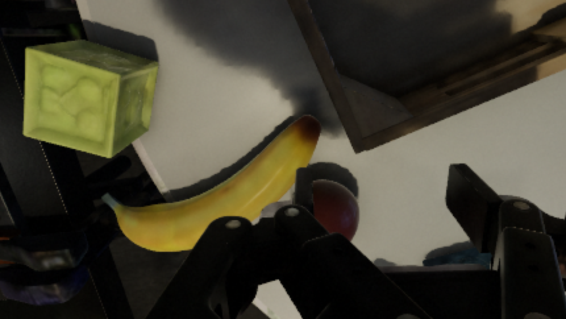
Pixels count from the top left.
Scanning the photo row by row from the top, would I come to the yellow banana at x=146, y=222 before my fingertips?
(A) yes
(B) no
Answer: (B) no
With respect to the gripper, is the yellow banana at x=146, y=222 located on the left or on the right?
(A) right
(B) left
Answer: (B) left
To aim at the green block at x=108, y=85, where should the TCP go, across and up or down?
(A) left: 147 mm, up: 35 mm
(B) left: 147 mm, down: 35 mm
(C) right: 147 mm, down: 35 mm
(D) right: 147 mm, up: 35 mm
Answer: (A) left: 147 mm, up: 35 mm
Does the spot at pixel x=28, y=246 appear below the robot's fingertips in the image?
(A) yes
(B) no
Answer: (A) yes
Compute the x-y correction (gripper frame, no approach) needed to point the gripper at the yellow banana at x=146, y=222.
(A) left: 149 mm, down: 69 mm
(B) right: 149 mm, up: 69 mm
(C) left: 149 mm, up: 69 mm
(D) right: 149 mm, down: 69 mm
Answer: (A) left: 149 mm, down: 69 mm
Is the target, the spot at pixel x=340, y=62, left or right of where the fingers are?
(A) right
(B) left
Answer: (B) left
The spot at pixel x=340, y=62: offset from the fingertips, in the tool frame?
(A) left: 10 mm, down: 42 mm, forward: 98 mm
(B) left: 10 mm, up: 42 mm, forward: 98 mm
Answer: (B) left: 10 mm, up: 42 mm, forward: 98 mm
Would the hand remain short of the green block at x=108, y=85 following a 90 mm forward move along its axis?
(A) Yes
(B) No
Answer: (B) No
